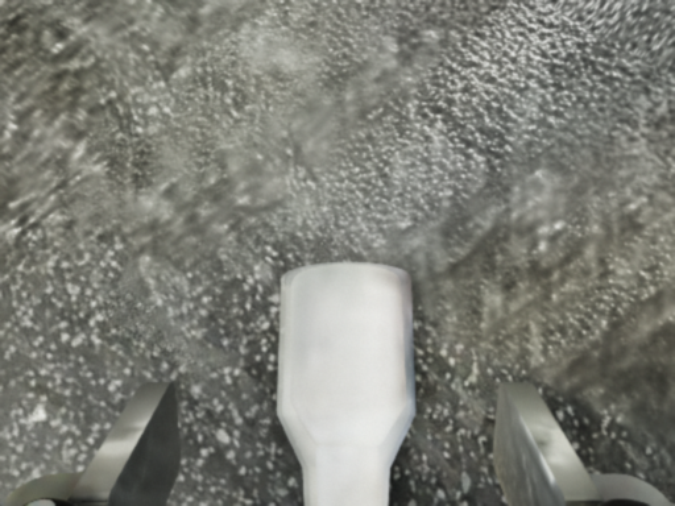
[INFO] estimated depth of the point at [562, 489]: 9.0 cm
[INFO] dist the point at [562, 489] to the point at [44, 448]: 15.8 cm
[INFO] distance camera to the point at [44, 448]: 18.2 cm
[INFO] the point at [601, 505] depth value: 8.4 cm
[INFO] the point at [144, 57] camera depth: 23.8 cm
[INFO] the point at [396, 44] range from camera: 24.1 cm
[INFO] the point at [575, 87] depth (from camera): 23.2 cm
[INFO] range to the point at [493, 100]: 23.0 cm
